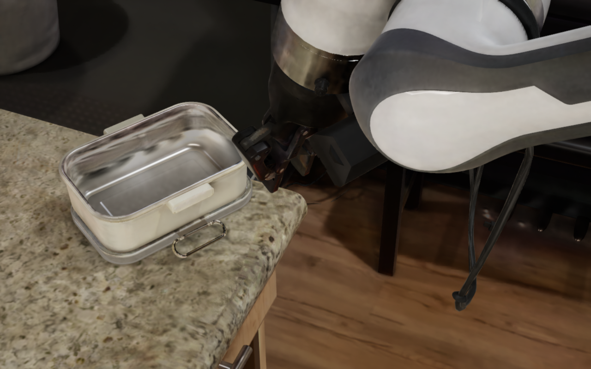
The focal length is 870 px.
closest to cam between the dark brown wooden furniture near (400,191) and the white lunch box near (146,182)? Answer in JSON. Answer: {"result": "white lunch box"}
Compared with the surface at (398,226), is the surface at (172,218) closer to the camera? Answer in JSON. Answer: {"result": true}
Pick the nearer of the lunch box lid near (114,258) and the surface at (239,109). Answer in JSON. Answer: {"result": "lunch box lid near (114,258)"}
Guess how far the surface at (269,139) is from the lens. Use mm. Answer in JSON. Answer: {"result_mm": 770}
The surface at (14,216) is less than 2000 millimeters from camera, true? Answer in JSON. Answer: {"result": true}
